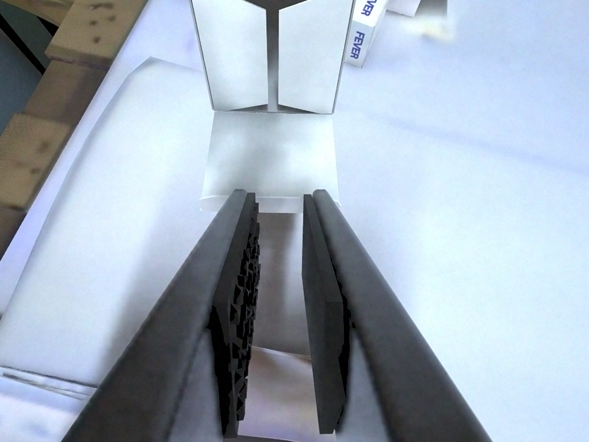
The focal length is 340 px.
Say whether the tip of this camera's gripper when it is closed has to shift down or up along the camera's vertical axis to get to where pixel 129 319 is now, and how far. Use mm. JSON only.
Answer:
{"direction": "down", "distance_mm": 60}

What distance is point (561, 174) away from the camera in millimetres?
275

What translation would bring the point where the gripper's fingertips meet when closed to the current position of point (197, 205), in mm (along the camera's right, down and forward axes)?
(-68, -15, 154)

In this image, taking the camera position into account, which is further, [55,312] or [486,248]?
[486,248]

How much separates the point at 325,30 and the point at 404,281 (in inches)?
7.23

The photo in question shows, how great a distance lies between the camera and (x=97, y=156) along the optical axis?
0.805 feet

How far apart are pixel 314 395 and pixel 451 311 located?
11.3 cm

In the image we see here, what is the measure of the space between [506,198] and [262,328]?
21.2cm

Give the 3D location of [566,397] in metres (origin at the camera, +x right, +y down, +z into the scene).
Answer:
(0.176, 0.114, 0.218)

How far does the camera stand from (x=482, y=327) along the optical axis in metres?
0.230

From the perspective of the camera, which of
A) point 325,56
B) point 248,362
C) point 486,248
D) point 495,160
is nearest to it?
point 248,362

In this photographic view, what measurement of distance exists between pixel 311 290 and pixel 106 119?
0.257 metres

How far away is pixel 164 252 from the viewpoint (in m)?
0.234

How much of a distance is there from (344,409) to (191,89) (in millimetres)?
285

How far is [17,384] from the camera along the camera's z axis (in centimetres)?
19.3

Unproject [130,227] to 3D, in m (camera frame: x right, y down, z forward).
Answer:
(-0.115, 0.005, 0.236)

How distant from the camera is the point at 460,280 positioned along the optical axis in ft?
0.786

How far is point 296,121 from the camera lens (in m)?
0.123

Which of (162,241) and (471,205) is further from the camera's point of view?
(471,205)

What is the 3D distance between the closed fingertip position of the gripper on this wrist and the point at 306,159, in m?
0.034

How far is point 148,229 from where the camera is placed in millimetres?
237

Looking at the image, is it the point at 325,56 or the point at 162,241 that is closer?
the point at 325,56

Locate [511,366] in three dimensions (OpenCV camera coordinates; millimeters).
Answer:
(144, 96, 222)

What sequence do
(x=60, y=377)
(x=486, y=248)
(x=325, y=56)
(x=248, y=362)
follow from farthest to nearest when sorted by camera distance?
(x=486, y=248) → (x=60, y=377) → (x=325, y=56) → (x=248, y=362)

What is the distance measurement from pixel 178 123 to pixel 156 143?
0.079 feet

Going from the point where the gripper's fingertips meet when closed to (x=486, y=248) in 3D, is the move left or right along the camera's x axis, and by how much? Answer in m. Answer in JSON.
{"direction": "right", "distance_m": 0.146}

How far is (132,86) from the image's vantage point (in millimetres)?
268
